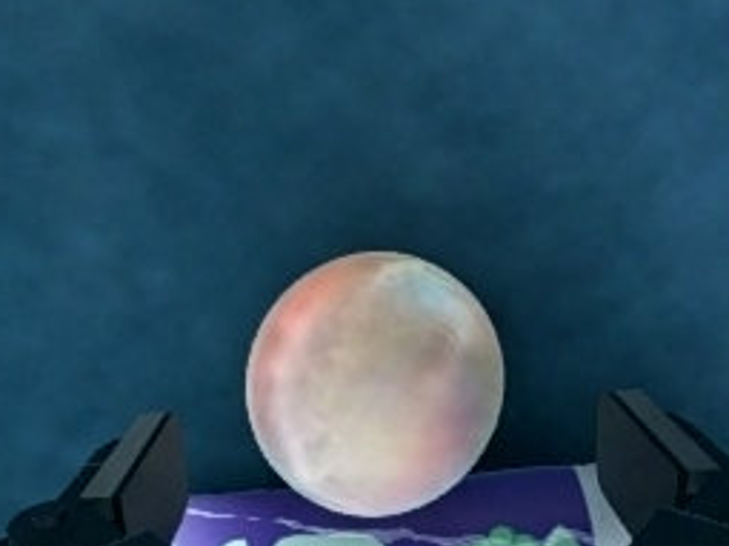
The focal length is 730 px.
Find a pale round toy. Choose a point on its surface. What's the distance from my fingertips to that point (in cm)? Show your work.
Where the fingertips would meet: pixel (388, 434), depth ≈ 15.6 cm
Pale round toy: pixel (413, 381), depth ≈ 14.7 cm
Forward = object depth - fingertip depth = 14.7 - 15.6 = -0.9 cm
Right of the fingertips ≈ 0.5 cm
Down from the fingertips ≈ -1.2 cm
Total distance = sqrt(forward^2 + right^2 + down^2) = sqrt((-0.9)^2 + 0.5^2 + (-1.2)^2) = 1.6 cm
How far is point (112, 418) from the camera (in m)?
0.216
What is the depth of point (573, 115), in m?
0.190
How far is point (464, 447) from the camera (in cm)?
15.7
